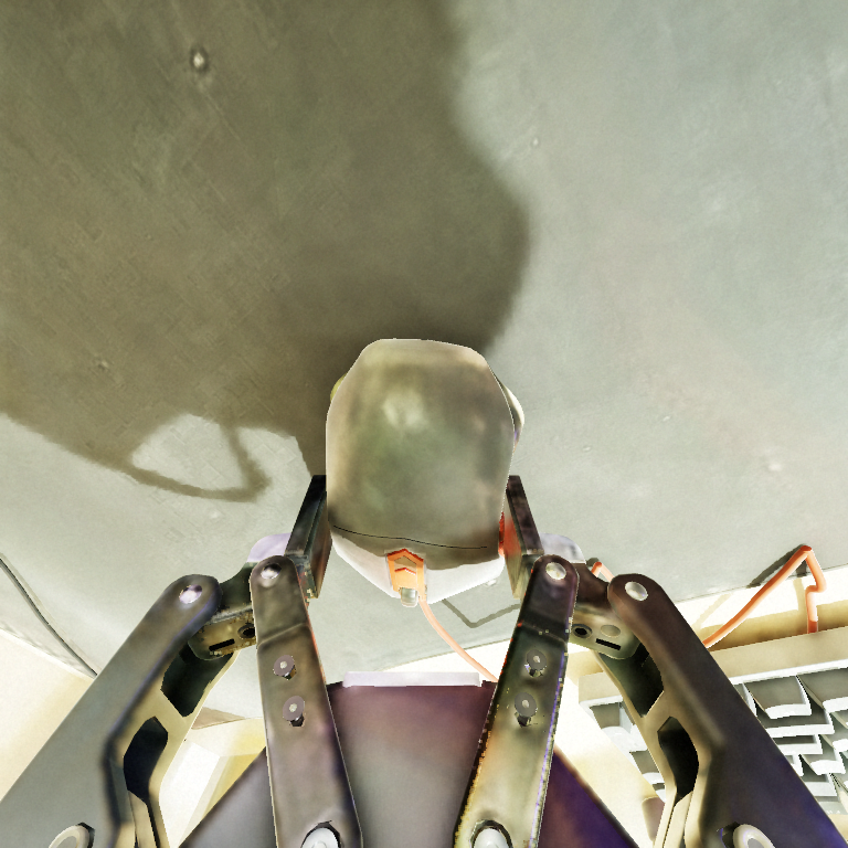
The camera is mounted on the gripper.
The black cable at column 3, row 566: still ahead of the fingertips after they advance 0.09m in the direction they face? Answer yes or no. No.
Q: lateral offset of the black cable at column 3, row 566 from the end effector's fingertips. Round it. Best guess: 0.27m left.
